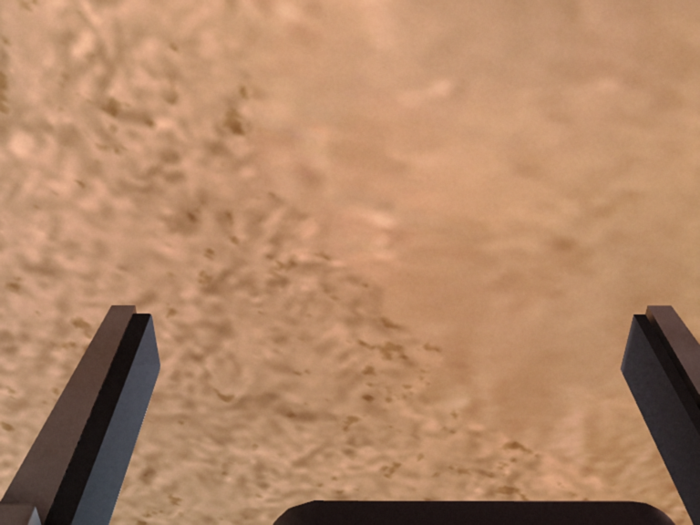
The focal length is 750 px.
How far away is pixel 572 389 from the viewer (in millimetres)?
547

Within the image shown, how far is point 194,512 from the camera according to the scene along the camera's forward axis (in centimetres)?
61.3

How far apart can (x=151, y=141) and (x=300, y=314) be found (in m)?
0.151

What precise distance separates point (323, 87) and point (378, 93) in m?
0.032

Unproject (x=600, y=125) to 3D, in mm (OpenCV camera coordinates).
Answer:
(147, -81, 443)

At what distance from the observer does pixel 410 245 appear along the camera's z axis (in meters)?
0.485

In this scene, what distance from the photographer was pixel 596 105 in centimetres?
43.7

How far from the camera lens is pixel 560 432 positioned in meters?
0.569

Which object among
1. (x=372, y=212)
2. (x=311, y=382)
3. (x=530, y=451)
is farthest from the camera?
(x=530, y=451)

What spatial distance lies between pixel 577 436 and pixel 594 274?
14.4 centimetres

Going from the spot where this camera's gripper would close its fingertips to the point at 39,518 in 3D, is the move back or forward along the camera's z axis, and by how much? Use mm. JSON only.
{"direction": "back", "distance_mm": 41}

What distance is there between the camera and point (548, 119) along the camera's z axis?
44.1 centimetres

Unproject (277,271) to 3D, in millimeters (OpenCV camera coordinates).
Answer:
(-47, 6, 494)

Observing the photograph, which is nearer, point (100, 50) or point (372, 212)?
point (100, 50)

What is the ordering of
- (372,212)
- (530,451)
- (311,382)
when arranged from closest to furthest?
(372,212)
(311,382)
(530,451)

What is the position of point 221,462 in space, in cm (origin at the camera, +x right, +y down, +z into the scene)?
(-10.0, 15.5, 58.4)

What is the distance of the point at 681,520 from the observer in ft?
2.036

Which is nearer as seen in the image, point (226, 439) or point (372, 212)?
point (372, 212)

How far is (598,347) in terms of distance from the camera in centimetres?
52.8

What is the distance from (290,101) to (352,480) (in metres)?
0.311

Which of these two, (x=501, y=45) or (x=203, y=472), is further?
(x=203, y=472)

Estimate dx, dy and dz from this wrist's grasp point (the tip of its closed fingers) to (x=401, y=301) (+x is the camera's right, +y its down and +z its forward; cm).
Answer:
(2.8, 1.3, 37.5)

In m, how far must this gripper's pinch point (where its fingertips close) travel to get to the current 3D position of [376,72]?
0.318

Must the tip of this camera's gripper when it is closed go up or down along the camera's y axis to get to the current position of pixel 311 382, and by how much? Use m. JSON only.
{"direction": "down", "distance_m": 0.073}

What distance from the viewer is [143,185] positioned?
46.2 cm

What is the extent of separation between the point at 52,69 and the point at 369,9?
18.1cm

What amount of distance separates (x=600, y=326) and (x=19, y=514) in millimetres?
480
